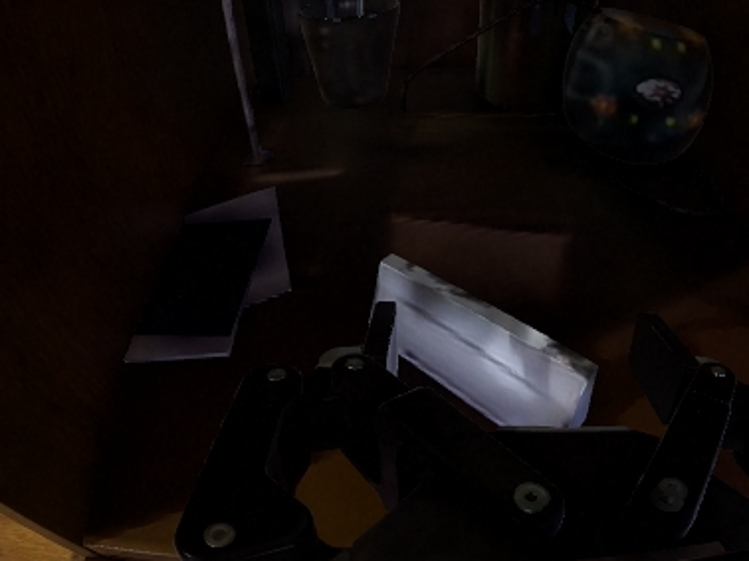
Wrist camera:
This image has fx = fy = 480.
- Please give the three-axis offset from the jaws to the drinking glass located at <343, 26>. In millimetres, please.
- Left: 89 millimeters; up: 125 millimeters; forward: 176 millimeters
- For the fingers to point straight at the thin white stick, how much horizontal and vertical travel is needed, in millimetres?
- Left: 141 millimeters; up: 138 millimeters
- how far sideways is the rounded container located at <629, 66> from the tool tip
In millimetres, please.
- Right: 80 millimeters
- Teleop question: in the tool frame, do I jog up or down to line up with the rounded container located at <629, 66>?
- Up
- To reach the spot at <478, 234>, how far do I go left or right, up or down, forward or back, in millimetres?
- Left: 7 millimeters; up: 6 millimeters; forward: 80 millimeters
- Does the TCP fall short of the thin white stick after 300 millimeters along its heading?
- No
